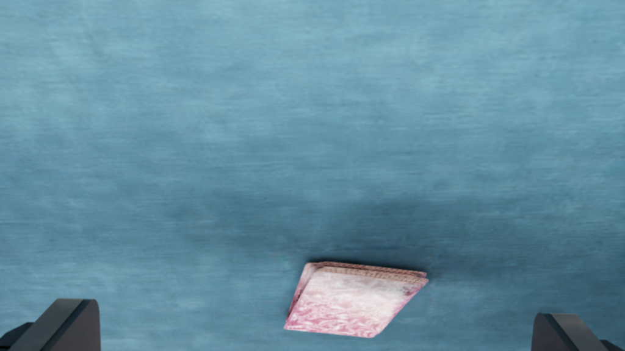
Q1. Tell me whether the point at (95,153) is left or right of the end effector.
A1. left

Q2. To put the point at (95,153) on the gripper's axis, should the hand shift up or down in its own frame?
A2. up

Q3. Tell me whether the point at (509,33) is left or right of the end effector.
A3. right

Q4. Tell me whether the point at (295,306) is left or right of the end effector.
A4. left

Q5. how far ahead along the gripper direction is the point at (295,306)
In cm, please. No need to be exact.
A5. 25 centimeters

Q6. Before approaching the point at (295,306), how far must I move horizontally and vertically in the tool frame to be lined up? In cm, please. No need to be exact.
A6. 1 centimeter left; 9 centimeters down

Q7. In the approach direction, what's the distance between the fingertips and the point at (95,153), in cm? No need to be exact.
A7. 15 centimeters

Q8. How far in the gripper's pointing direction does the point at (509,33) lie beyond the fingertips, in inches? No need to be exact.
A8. 4 inches

